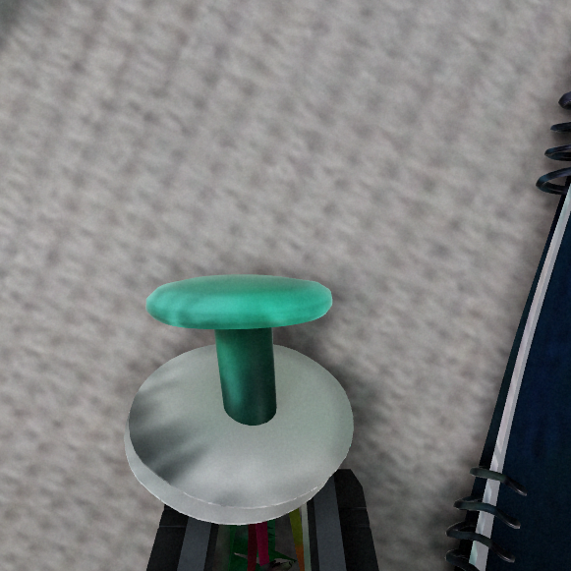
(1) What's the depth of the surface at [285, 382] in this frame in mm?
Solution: 111 mm.
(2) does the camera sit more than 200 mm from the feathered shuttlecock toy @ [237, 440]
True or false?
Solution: False.
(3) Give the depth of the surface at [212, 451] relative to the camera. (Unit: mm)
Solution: 91 mm.
